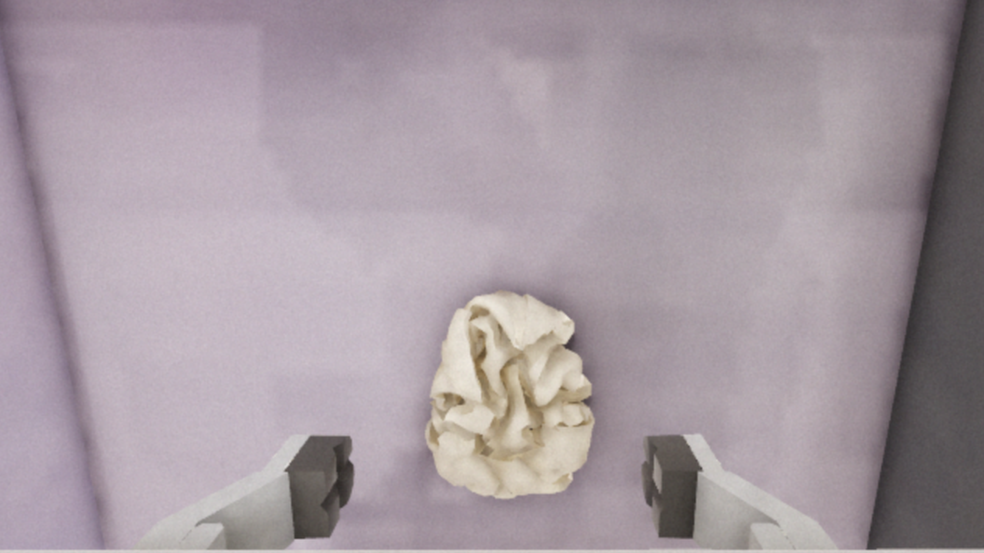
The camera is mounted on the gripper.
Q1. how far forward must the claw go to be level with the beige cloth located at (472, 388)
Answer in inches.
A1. 1.9 inches.

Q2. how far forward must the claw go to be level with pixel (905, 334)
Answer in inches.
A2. 3.0 inches.

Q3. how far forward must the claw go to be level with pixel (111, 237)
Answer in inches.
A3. 3.0 inches.

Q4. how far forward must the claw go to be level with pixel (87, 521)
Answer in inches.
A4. 3.0 inches.

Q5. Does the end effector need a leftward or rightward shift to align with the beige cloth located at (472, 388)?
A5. Left.

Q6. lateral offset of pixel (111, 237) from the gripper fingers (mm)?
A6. Left: 162 millimetres.

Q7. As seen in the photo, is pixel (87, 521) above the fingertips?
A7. No.

